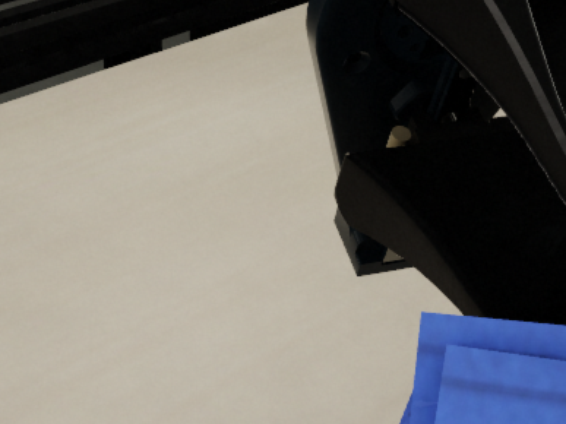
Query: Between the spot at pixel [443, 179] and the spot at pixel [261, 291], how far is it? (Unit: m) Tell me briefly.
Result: Roughly 0.143 metres.
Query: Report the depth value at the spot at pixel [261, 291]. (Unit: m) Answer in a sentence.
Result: It's roughly 0.408 metres from the lens.
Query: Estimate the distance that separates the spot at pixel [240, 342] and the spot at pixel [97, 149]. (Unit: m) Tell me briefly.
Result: Somewhere around 0.139 metres.
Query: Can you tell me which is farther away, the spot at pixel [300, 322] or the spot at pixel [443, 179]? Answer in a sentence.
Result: The spot at pixel [300, 322] lies farther out.
